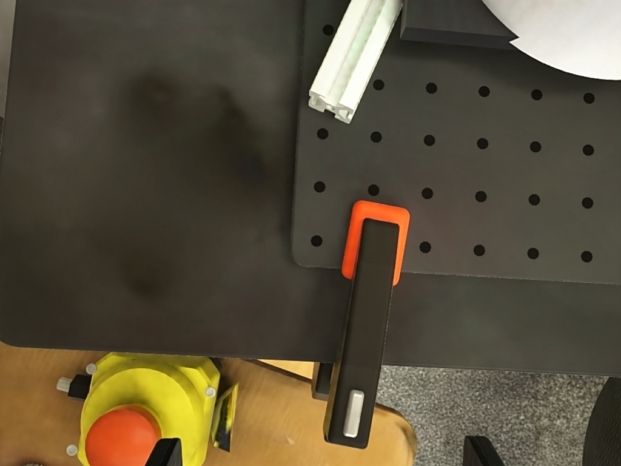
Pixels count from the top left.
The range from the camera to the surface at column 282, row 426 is 0.328 meters.
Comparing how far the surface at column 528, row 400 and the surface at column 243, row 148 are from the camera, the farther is the surface at column 528, row 400.
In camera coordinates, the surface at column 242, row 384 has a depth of 0.330 meters.
